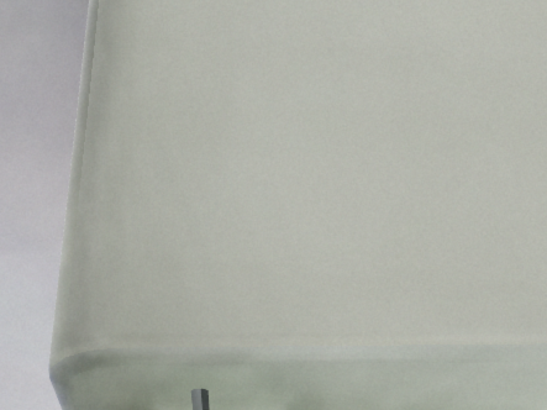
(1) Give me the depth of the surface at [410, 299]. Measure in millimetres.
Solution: 85 millimetres
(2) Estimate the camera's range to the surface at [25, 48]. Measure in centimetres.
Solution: 15.7 centimetres
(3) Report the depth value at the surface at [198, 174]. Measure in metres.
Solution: 0.090 metres
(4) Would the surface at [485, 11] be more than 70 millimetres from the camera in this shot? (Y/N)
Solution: Y
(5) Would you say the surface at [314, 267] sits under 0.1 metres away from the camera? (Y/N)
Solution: Y
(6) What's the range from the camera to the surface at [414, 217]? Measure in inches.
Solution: 3.5 inches
